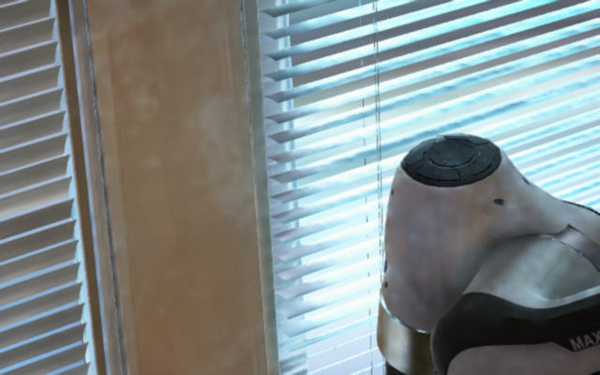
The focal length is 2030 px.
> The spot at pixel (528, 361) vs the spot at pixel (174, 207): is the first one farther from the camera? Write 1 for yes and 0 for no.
0
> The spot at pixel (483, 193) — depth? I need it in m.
~1.39 m
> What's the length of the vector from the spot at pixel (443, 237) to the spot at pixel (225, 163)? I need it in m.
~0.35 m
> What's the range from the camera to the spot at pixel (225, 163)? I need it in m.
~1.71 m
